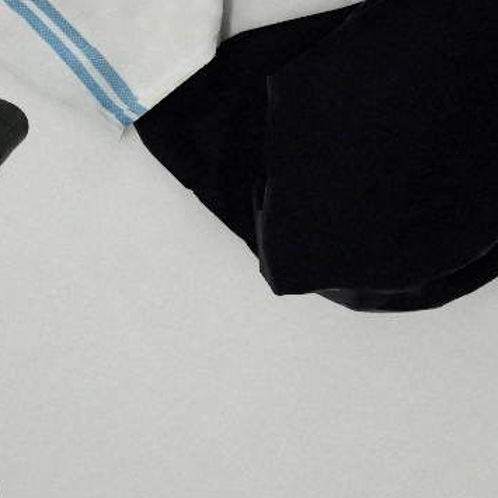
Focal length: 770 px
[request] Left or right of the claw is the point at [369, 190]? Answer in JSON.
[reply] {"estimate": "right"}
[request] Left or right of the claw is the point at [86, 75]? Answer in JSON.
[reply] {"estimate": "left"}
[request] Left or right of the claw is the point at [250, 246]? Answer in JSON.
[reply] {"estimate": "left"}
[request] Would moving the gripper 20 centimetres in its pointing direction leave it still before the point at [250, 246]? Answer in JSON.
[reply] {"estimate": true}
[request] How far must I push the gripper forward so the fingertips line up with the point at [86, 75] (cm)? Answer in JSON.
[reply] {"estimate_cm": 39.9}
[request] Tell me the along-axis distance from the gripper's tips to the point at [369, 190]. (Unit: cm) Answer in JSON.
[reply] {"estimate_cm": 33.8}
